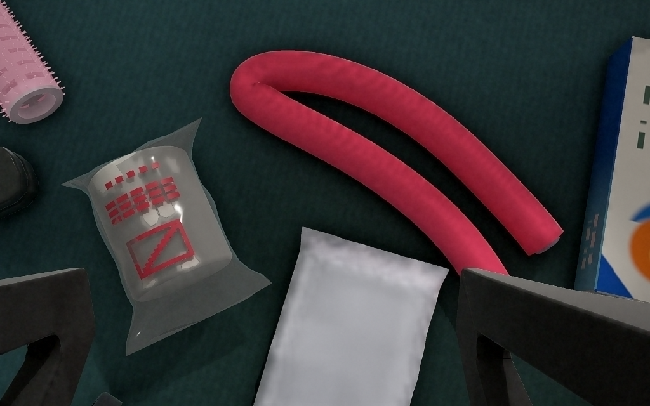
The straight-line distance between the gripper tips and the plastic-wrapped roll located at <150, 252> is 8.0 cm.
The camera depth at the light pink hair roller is 21.0 cm.
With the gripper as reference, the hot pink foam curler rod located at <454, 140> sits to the right.
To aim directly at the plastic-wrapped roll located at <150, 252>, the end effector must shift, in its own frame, down.
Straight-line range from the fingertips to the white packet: 8.9 cm.
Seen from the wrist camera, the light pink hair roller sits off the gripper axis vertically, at 2.7 cm up.
